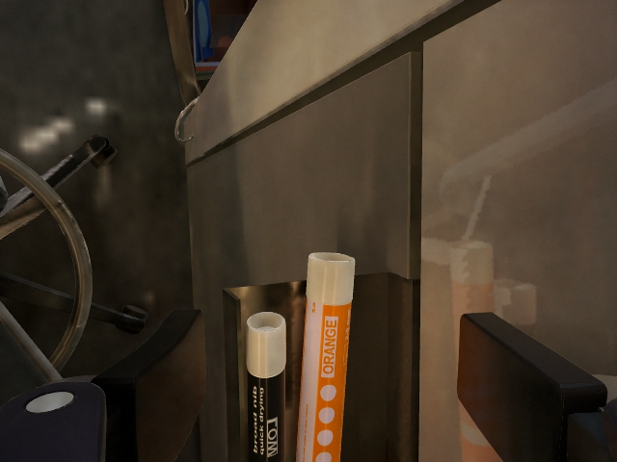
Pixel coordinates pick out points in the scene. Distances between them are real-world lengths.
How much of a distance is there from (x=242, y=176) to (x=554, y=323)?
367 millimetres

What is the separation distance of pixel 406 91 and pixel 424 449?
0.483ft

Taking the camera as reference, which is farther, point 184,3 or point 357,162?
point 184,3

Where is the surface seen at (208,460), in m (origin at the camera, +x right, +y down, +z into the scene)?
(-0.227, 0.524, 0.906)

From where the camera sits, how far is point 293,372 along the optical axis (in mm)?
163

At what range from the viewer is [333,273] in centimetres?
14.5

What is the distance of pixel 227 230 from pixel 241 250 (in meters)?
0.086

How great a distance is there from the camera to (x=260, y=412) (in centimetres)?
13.9

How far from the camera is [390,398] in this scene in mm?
181

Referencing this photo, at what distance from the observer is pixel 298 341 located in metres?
0.162

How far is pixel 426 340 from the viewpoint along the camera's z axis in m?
0.159

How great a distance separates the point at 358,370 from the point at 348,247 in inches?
2.60

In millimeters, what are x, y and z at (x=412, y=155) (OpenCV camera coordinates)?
(42, -31, 162)

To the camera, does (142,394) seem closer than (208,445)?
Yes

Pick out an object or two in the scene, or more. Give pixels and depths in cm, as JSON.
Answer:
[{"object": "black marker", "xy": [273, 377], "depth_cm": 13.9}, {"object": "office chair", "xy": [33, 369], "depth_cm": 25.9}, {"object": "orange marker", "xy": [320, 425], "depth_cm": 14.9}]

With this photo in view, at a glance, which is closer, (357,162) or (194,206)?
(357,162)

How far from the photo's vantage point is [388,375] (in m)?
0.182

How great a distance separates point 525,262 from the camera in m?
0.115
